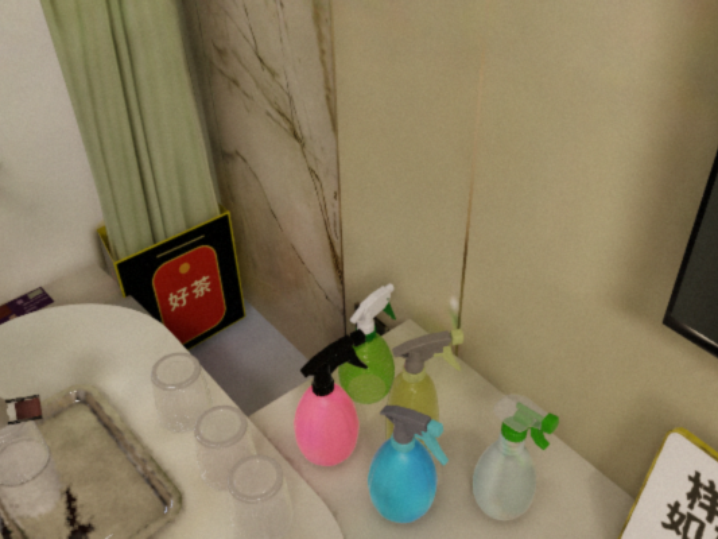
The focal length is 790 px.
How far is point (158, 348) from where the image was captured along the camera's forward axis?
4.258 ft

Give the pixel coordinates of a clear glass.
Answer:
(186, 375)

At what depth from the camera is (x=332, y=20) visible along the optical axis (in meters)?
1.163

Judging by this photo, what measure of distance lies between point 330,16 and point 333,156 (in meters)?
0.247

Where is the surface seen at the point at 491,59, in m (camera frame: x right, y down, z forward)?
(0.157, -0.250, 0.940)

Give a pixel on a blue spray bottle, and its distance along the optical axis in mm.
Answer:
(389, 474), 1009 mm

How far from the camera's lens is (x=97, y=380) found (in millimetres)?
1248

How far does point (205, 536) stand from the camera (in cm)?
103.9

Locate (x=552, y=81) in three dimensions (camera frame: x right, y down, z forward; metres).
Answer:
(0.216, -0.209, 0.877)

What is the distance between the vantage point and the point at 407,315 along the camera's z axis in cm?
136.4

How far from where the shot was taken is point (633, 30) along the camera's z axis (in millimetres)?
767

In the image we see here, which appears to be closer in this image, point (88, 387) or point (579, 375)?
point (579, 375)

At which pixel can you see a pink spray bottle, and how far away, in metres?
(322, 441), 1.090 metres

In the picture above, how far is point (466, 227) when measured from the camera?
1.119 meters

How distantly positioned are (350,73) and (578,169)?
42.5cm

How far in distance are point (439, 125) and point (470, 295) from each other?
26.7cm

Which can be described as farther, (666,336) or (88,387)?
(88,387)

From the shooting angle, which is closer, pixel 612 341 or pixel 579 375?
pixel 612 341

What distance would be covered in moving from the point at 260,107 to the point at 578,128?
2.417 ft

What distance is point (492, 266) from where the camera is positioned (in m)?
1.112
